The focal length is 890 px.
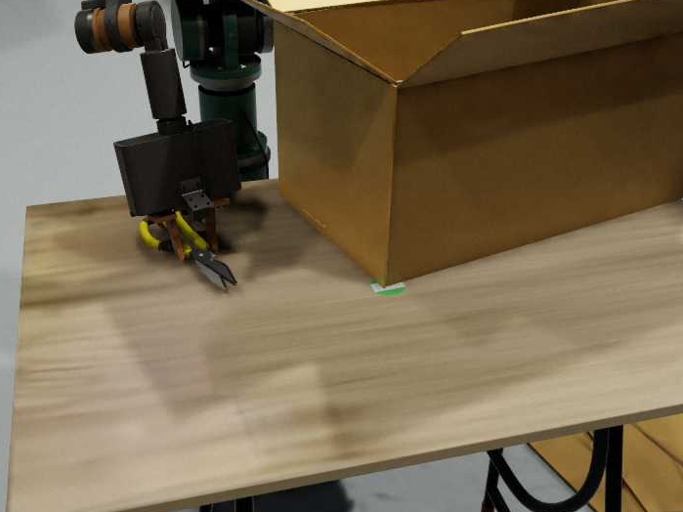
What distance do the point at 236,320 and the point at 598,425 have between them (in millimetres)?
412

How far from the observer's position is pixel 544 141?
1110mm

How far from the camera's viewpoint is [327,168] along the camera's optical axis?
1140mm

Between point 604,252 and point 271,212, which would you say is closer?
point 604,252

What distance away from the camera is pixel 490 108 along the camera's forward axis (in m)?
1.040

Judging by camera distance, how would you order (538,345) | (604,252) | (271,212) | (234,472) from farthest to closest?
(271,212)
(604,252)
(538,345)
(234,472)

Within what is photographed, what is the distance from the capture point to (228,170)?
110.8 cm

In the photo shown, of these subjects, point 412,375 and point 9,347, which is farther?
point 9,347

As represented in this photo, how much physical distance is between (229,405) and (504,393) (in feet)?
0.935

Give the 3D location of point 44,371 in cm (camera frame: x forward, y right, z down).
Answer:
(94.9, -31.8, 12.4)

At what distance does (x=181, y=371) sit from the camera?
0.952 metres

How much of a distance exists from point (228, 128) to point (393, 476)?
3.365 feet

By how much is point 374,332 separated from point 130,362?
274 millimetres

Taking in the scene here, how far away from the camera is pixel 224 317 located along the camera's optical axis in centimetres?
103.9

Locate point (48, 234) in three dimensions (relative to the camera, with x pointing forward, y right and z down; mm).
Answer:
(1195, -395, -28)

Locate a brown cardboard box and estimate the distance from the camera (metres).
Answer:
[448,68], 0.941 metres

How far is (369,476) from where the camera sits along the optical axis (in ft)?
6.145

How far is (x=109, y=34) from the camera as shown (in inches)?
40.43
